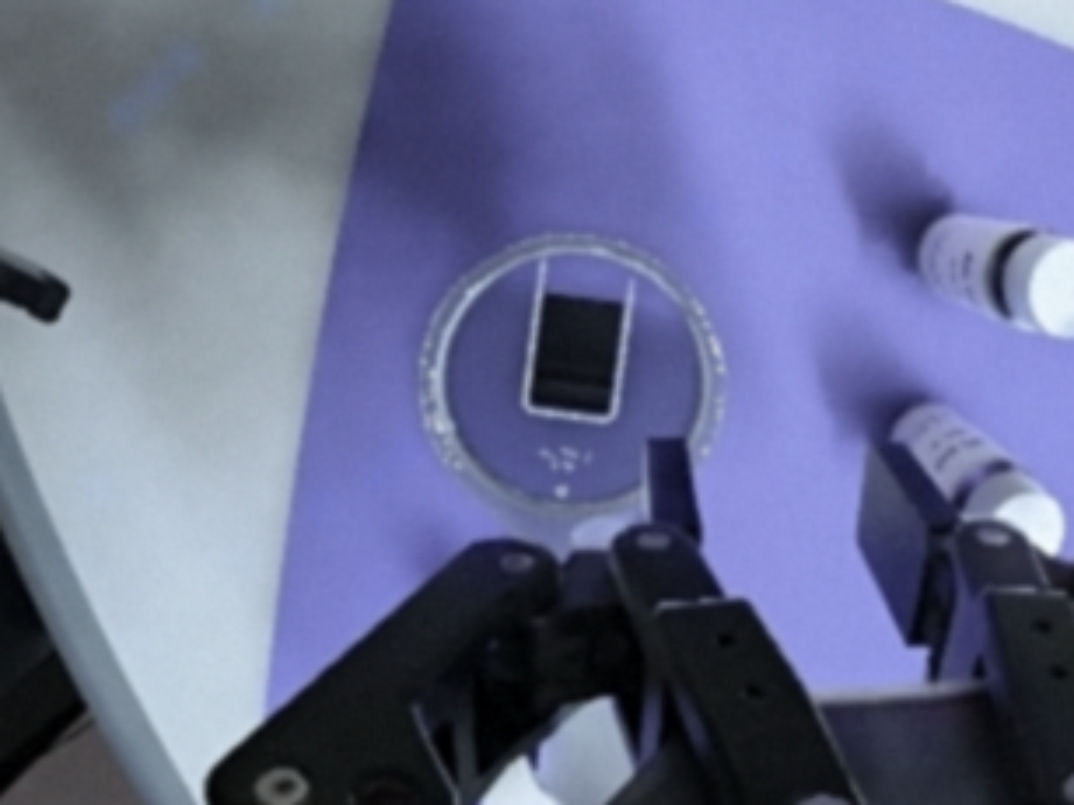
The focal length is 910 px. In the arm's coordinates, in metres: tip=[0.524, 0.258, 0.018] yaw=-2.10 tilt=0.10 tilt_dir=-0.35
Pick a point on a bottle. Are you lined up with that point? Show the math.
Bottle: pixel (960, 271)
Going straight down, the gripper lands at: (724, 382)
Error right in the image ≈ 0.055 m
Error up in the image ≈ 0.036 m
Image right, in the arm's axes = (cos(yaw), sin(yaw)) = (cos(-2.10), sin(-2.10)) = (-0.505, -0.863)
Image up, in the arm's axes = (-sin(yaw), cos(yaw)) = (0.863, -0.505)
Move = error right × image right + error up × image up = 0.055 × (-0.505, -0.863) + 0.036 × (0.863, -0.505) = (0.003, -0.066) m
Goal = tip + move = (0.524, 0.258) + (0.003, -0.066) = (0.527, 0.192) m
Length of the move = √(0.003² + (-0.066)²) = 0.066 m
Lined up (within 0.02 m)? 0.066 ≥ 0.02, so no
